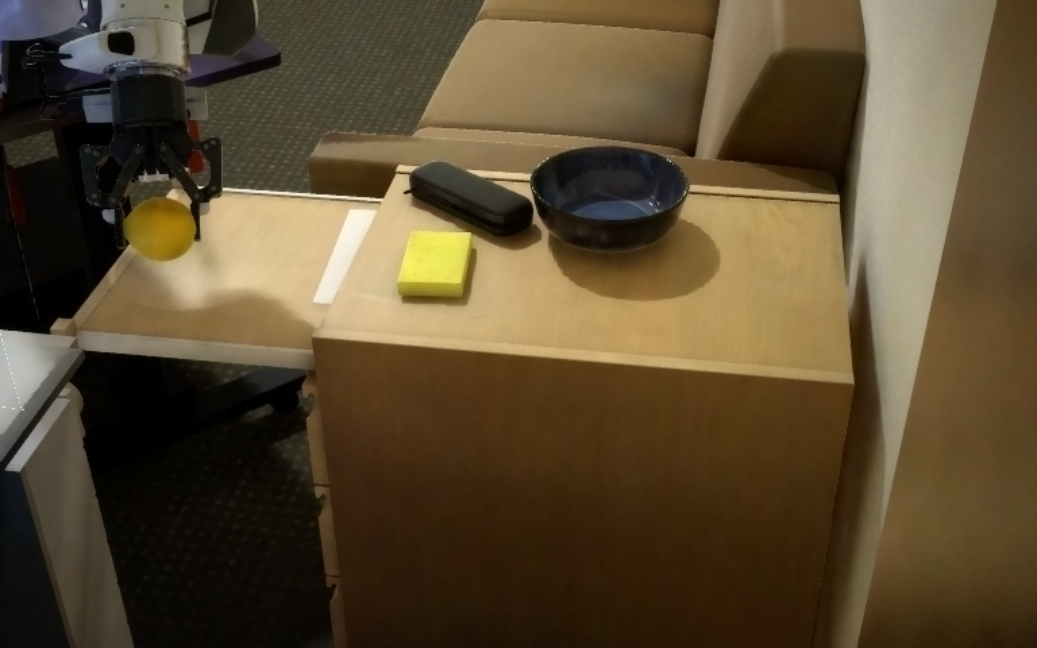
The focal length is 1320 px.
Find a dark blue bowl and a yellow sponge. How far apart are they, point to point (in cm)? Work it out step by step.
Dark blue bowl: at (623, 216), depth ≈ 157.8 cm
Yellow sponge: at (430, 273), depth ≈ 146.6 cm
Offset across the image ≈ 23.4 cm
Depth offset = 157.8 − 146.6 = 11.2 cm
Distance = √(offset across the image² + depth offset²) = √(23.4² + 11.2²) = 25.9 cm
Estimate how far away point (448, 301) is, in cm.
145.1
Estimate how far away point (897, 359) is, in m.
1.285
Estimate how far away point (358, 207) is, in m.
1.708
